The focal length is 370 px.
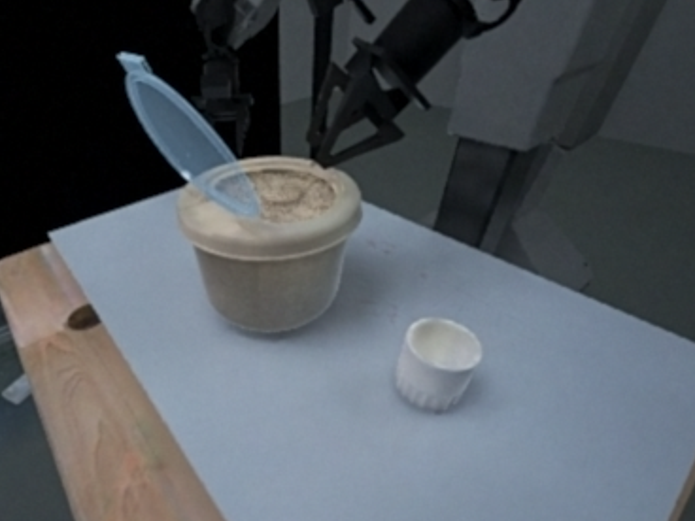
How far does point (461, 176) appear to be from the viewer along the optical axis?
35.96 inches

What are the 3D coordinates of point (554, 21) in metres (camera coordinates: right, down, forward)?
(0.291, -0.369, 0.707)

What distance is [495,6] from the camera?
745 millimetres

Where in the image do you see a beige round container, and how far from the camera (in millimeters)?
(227, 235), 321 millimeters

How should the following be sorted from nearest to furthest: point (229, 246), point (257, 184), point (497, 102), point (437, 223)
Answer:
point (229, 246) < point (257, 184) < point (497, 102) < point (437, 223)

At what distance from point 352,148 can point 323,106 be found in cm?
7.5

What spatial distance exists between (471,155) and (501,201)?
0.389ft

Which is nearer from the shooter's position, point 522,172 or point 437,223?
point 522,172

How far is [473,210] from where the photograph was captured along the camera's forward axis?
927mm

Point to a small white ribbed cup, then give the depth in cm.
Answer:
(429,367), 33.7 cm

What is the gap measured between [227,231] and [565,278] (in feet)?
3.32

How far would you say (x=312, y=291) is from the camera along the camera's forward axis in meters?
0.39

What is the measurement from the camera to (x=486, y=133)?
0.83 metres

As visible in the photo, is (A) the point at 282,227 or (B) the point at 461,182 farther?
(B) the point at 461,182

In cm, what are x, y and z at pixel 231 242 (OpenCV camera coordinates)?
(-11.4, -1.8, 31.9)

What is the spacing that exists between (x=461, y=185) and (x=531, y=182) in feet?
0.82

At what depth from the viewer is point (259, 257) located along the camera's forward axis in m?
0.33

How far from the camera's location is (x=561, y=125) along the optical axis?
2.875ft

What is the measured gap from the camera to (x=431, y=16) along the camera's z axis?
13.42 inches
